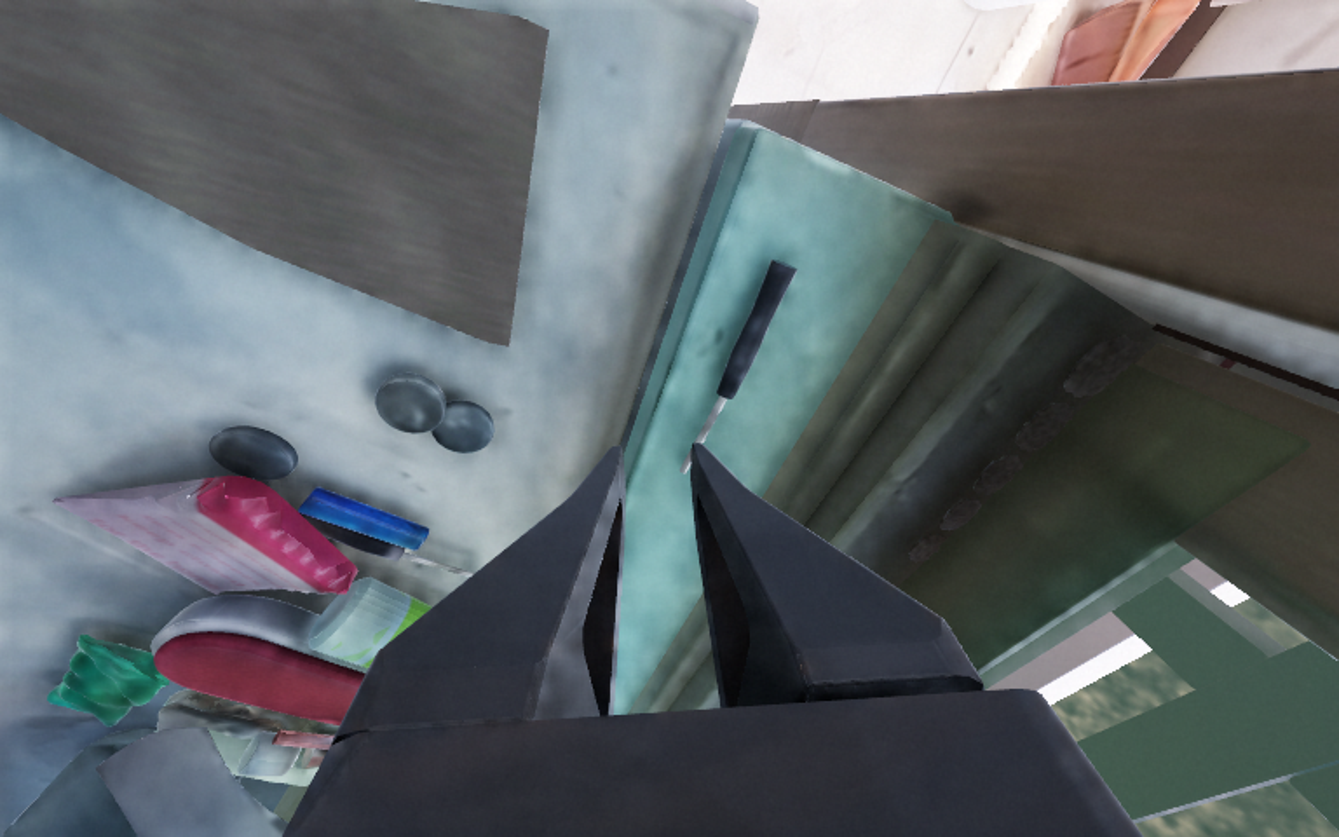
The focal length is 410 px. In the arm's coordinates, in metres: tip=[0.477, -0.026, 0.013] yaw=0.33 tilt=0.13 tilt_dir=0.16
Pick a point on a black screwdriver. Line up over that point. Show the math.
Black screwdriver: pixel (733, 377)
Where the gripper would land: (638, 385)
Error right in the image ≈ 0.027 m
Error up in the image ≈ 0.015 m
Image right, in the arm's axes = (cos(yaw), sin(yaw)) = (cos(0.33), sin(0.33)) = (0.946, 0.324)
Image up, in the arm's axes = (-sin(yaw), cos(yaw)) = (-0.324, 0.946)
Move = error right · image right + error up · image up = 0.027 · (0.946, 0.324) + 0.015 · (-0.324, 0.946) = (0.021, 0.023) m
Target = tip + move = (0.477, -0.026) + (0.021, 0.023) = (0.498, -0.003) m
Distance to move = √(0.021² + 0.023²) = 0.031 m
Already lined up (within 0.02 m)? 0.031 ≥ 0.02, so no
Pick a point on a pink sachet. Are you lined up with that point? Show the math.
Pink sachet: pixel (210, 520)
Where the gripper would land: (638, 385)
Error right in the image ≈ -0.142 m
Error up in the image ≈ -0.023 m
Image right, in the arm's axes = (cos(yaw), sin(yaw)) = (cos(0.33), sin(0.33)) = (0.946, 0.324)
Image up, in the arm's axes = (-sin(yaw), cos(yaw)) = (-0.324, 0.946)
Move = error right · image right + error up · image up = -0.142 · (0.946, 0.324) + (-0.023) · (-0.324, 0.946) = (-0.127, -0.068) m
Target = tip + move = (0.477, -0.026) + (-0.127, -0.068) = (0.350, -0.094) m
Distance to move = √((-0.127)² + (-0.068)²) = 0.144 m
Lined up (within 0.02 m)? 0.144 ≥ 0.02, so no
